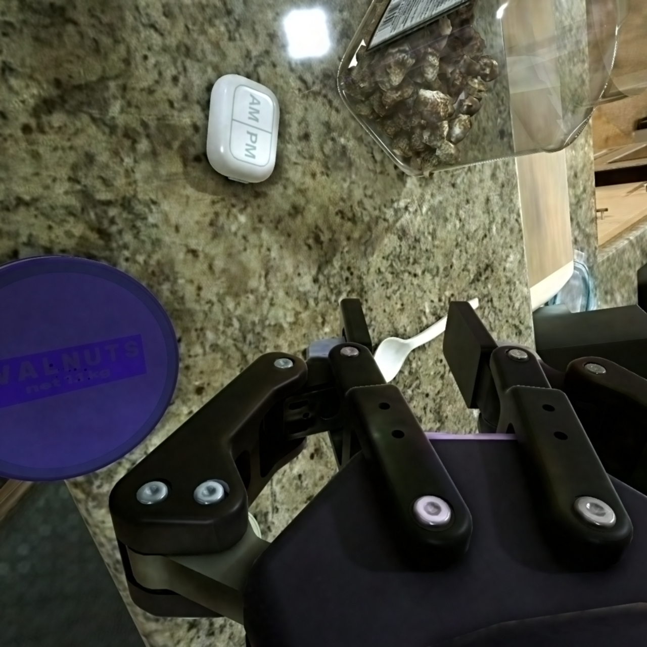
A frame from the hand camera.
### how to center the jaws on the white case @ (248, 149)? left or right, up or down, how much
(in centimeters) Round it. Return JSON. Positive means left and up.
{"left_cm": 7, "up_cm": 5}

### how far do my fingers have to go to hit the spot at pixel (115, 60), each way
(in centimeters) Round it. Return JSON. Count left and up and forward as positive.
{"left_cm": 14, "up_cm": 9, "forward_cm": 14}

### How far is the spot at pixel (34, 316) displaced sideways from the gripper fingers in centimeters? Round it. Return JSON. Count left as positive.
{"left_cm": 17}

### How far does the TCP still need to travel forward to reach the level of the white case @ (248, 149) in centimeters? Round it. Return JSON.
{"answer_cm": 15}

### Find: distance between gripper tips and the spot at pixel (263, 322). (in centimeters) Round it. Return JSON.
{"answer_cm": 17}

